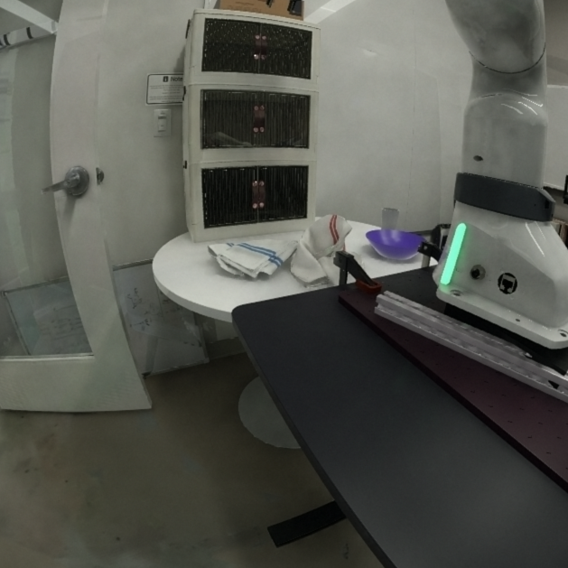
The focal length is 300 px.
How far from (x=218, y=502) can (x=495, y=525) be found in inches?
38.89

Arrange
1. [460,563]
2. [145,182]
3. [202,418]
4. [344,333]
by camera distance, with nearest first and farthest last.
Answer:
[460,563]
[344,333]
[145,182]
[202,418]

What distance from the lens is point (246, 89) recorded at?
83.6 centimetres

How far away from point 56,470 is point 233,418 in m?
0.83

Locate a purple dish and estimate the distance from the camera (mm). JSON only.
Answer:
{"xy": [402, 240], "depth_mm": 940}

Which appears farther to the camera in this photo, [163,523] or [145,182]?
[145,182]

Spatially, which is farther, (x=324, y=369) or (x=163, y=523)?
(x=163, y=523)

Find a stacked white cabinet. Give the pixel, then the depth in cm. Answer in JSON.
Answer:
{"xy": [249, 69], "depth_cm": 81.1}

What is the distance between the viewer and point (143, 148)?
3.426ft

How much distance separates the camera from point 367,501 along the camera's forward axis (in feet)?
0.54

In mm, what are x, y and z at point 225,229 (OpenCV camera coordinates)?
(-204, -186, 1009)

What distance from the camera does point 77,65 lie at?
60.4 centimetres

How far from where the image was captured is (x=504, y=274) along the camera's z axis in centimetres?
25.1

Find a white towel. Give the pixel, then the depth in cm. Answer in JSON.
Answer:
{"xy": [268, 249], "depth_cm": 75.3}

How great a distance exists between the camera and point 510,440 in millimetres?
180

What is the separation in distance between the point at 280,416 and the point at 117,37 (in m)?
1.74

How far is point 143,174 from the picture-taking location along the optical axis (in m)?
1.09

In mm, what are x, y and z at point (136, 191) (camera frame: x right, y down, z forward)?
(-618, -376, 1105)

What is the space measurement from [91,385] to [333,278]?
1116 mm

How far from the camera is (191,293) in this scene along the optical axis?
2.127 feet
